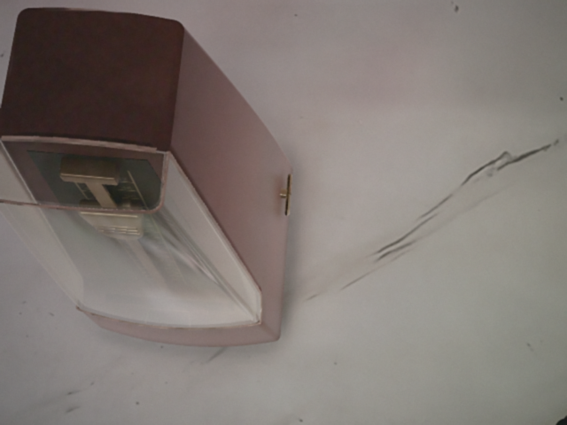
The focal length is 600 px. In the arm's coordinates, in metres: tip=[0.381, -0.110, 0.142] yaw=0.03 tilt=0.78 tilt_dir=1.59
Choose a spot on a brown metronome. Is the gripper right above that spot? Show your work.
Brown metronome: at (128, 97)
Spot straight below the gripper: (271, 375)
Gap right in the image ~ -0.030 m
Gap up in the image ~ 0.067 m
Image right, in the arm's axes = (cos(yaw), sin(yaw)) = (cos(0.03), sin(0.03)) = (1.000, 0.030)
Image up, in the arm's axes = (-sin(yaw), cos(yaw)) = (-0.030, 1.000)
Move = gap right * image right + gap up * image up = -0.030 * (1.000, 0.030) + 0.067 * (-0.030, 1.000) = (-0.032, 0.066) m
New position = tip + move = (0.381, -0.110) + (-0.032, 0.066) = (0.349, -0.044) m
Distance to move = sqrt((-0.032)**2 + 0.066**2) = 0.073 m
Lined up (within 0.02 m)? 0.073 >= 0.02, so no
